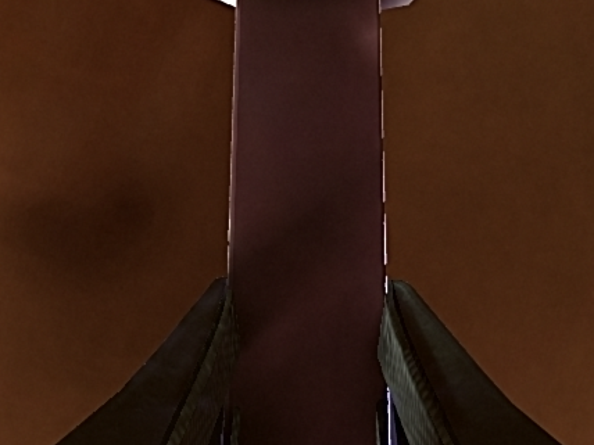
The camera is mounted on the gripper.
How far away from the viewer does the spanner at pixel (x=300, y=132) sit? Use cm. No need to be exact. 9 cm or so.
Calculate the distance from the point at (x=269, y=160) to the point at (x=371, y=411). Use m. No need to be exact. 0.04 m or so.
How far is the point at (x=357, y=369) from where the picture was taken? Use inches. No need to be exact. 4 in from the camera.
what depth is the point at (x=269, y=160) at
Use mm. Roughly 94 mm from the viewpoint.
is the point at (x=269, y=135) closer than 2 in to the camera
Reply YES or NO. NO
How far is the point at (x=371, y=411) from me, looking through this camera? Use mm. Roughly 94 mm.
